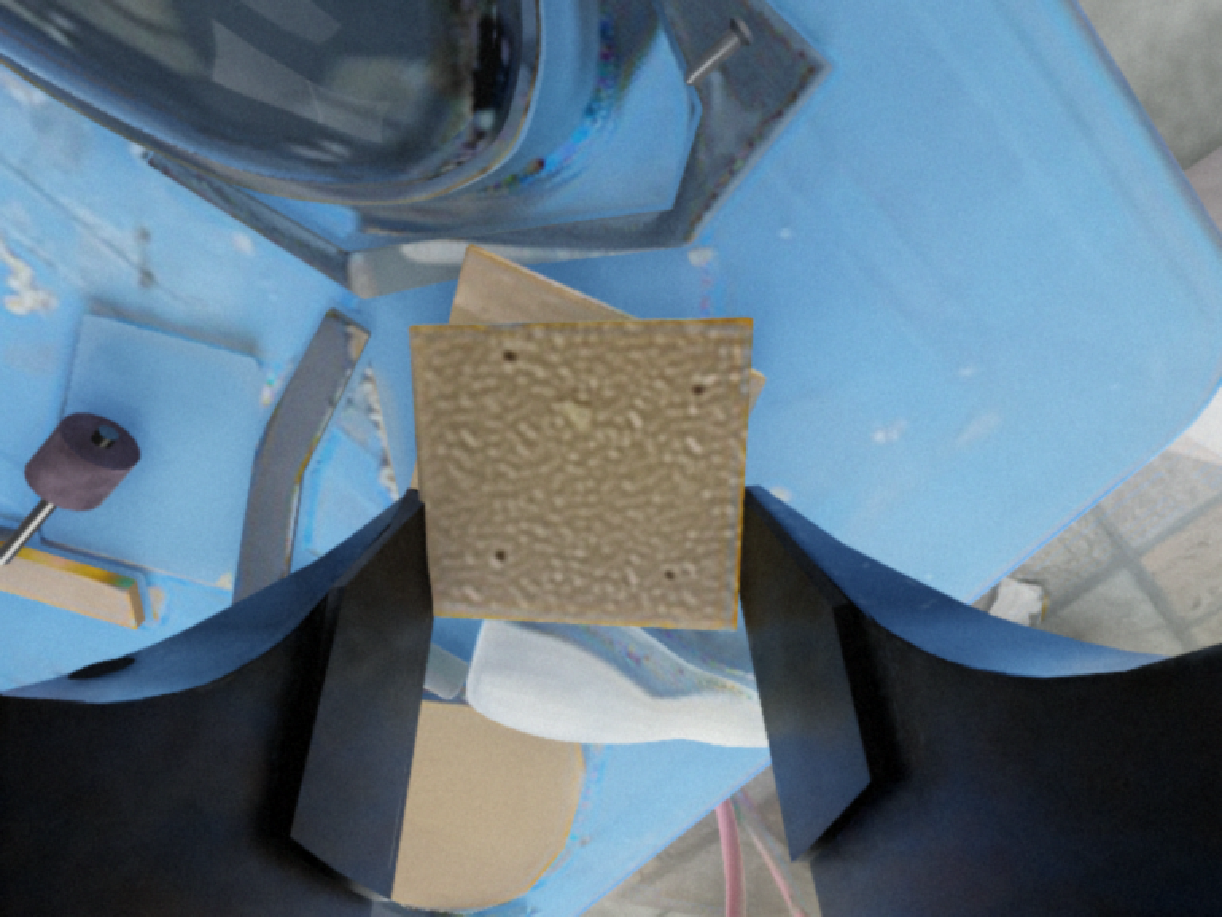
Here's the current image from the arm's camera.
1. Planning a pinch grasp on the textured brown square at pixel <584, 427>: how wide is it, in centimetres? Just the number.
5.9
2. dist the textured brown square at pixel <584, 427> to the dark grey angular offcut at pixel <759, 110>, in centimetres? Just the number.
6.5
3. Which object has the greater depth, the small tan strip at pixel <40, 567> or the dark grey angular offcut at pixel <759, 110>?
small tan strip
